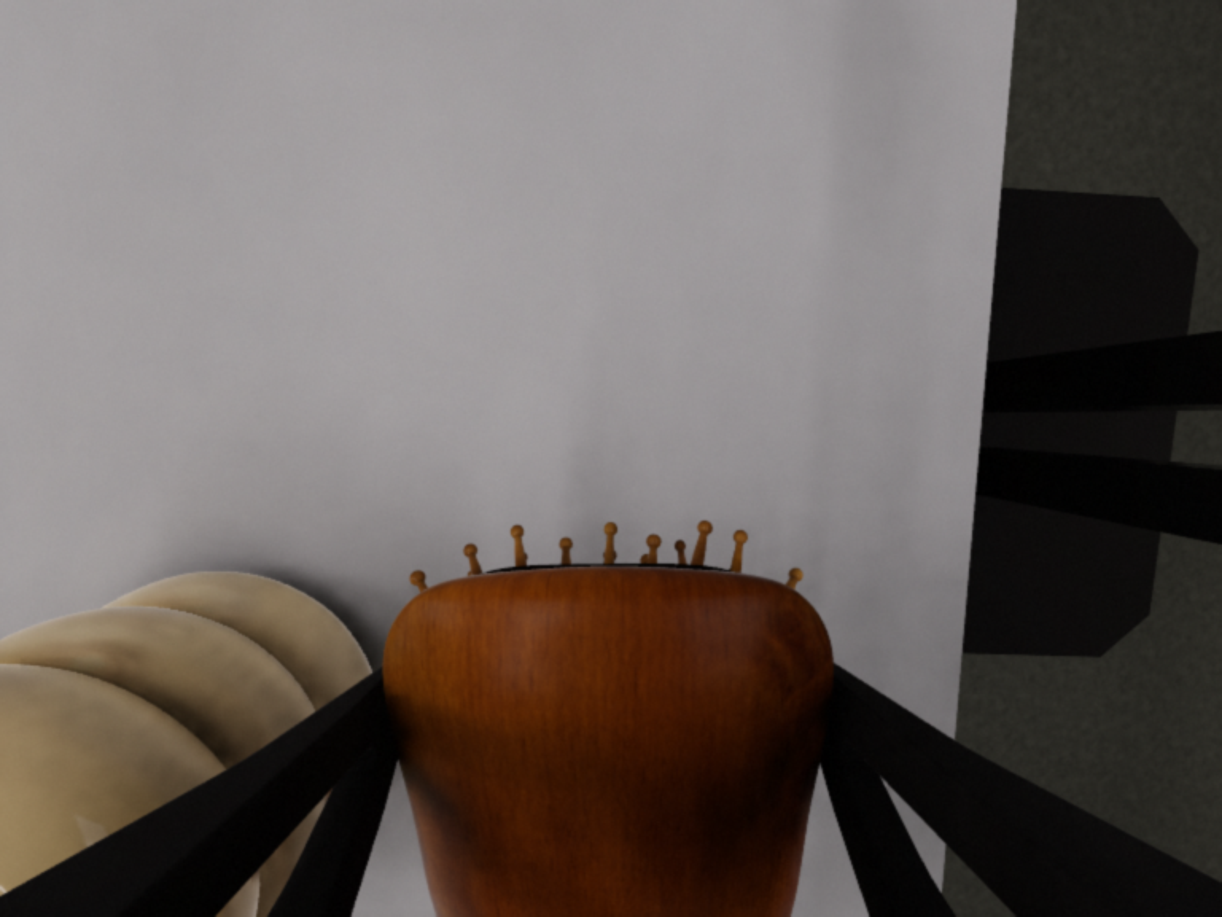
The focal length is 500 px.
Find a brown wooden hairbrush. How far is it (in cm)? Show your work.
Location: (613, 742)
Edges: (388, 718), (828, 718)
Span in pixels = 828 − 388 = 440 px
Actual span ≈ 7.9 cm
Depth = focal length × actual span ÷ span in pixels = 500 × 7.9 ÷ 440 = 9.0 cm
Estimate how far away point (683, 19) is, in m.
0.167
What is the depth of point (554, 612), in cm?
8.0
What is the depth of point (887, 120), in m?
0.172
